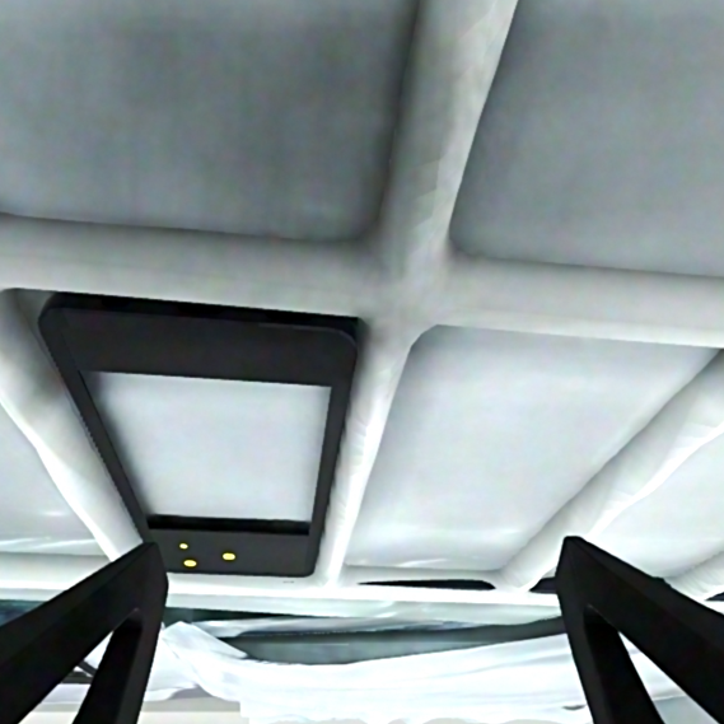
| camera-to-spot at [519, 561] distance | 24 centimetres. |
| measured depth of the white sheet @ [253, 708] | 58 centimetres. |
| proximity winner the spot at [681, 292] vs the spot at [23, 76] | The spot at [23, 76]. |
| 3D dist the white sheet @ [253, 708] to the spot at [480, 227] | 68 centimetres. |
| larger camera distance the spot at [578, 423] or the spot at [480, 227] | The spot at [578, 423]. |
